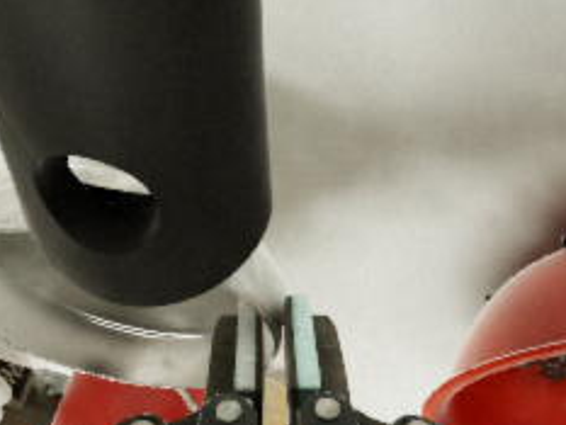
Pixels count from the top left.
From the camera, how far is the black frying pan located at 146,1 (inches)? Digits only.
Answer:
1.4
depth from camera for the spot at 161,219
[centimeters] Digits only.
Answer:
5.1
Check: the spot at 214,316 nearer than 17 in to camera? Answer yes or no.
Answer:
yes
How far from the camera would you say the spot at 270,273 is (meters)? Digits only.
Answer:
0.139
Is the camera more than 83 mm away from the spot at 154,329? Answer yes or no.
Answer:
yes
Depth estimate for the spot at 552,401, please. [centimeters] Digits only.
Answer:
23.8
